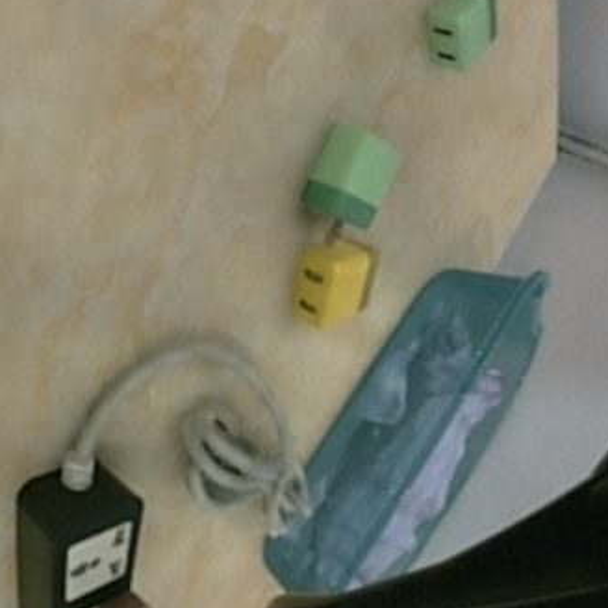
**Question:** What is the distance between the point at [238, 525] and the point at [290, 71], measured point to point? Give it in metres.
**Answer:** 0.302

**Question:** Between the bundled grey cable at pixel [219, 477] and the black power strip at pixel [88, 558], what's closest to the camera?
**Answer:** black power strip

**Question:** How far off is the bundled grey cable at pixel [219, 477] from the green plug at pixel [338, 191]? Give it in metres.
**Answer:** 0.147

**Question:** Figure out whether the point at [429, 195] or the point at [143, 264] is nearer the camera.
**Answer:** point at [143, 264]

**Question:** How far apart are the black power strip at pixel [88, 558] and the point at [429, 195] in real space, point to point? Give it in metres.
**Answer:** 0.327

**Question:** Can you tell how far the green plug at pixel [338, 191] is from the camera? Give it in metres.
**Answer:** 0.271

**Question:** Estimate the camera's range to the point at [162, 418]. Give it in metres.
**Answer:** 0.272

